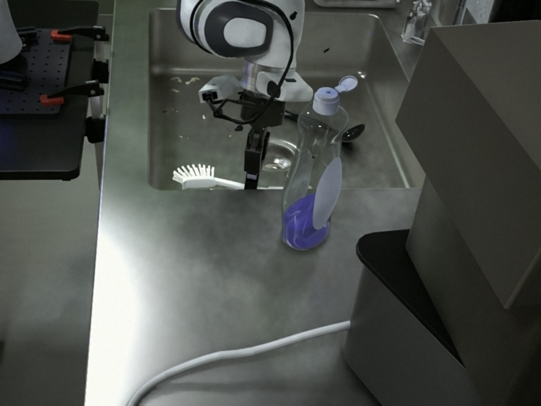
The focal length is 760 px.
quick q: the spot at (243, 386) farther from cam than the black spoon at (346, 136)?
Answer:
No.
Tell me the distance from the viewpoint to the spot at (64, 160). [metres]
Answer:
1.26
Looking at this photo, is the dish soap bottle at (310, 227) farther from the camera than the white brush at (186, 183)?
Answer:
No.
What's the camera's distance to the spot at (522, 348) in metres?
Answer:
0.66
